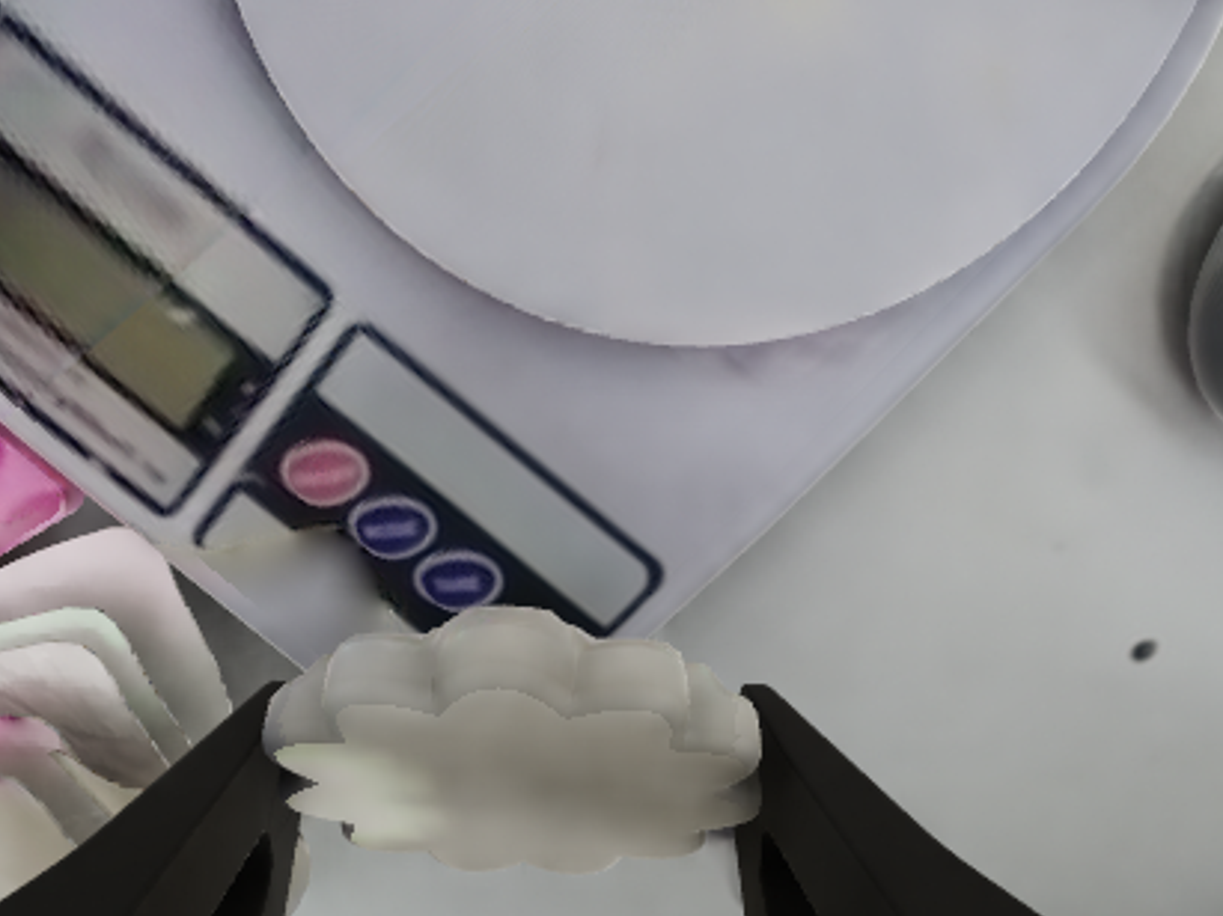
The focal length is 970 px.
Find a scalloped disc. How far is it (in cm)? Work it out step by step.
Position in the image: (659, 736)
Endpoints: (261, 740), (761, 740)
Apparent size = 761 - 261 = 500 px
Real size: about 4.4 cm
Distance from the camera = focal length * real size / apparent size = 970 * 4.4 / 500 = 8.5 cm
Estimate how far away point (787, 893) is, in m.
0.093
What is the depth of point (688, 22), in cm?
12.8
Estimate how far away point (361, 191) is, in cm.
13.8
